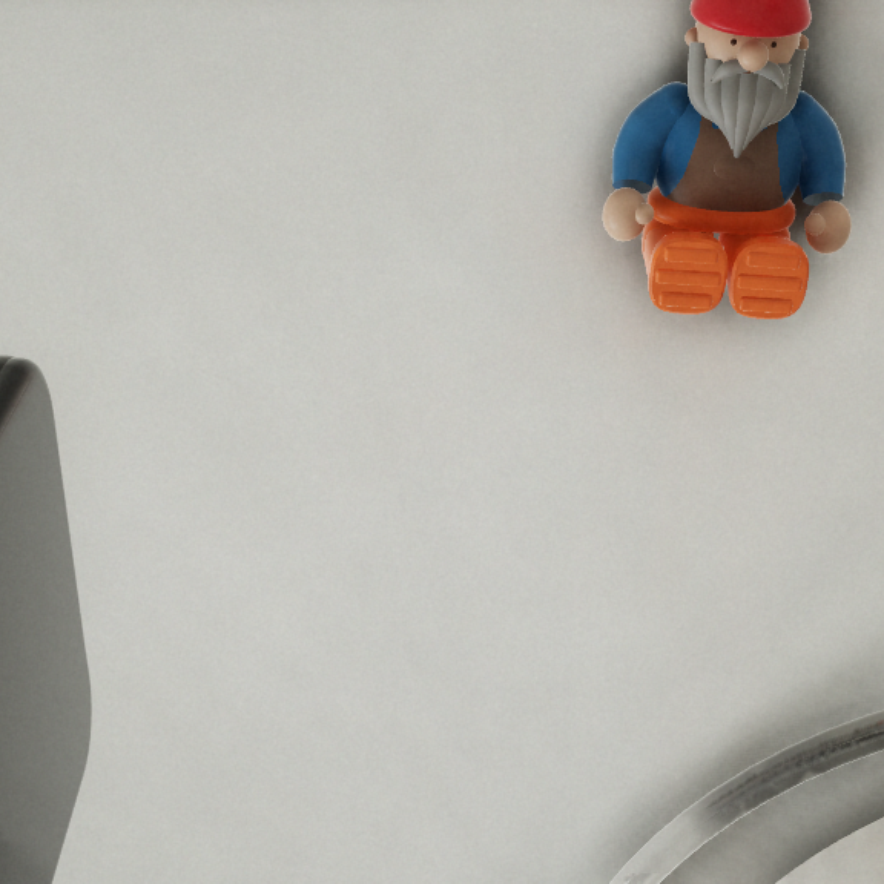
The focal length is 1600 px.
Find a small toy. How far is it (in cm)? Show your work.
Pixel: (738, 120)
Edges: (612, 159), (845, 159)
Span in the image = 845 - 612 = 233 px
Physical span ~ 2.4 cm
Depth = focal length * physical span / span in the image = 1600 * 2.4 / 233 = 16.5 cm
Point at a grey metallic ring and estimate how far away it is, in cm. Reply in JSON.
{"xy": [798, 766], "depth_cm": 19.2}
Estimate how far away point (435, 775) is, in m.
0.210
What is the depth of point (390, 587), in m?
0.196
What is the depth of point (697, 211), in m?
0.163
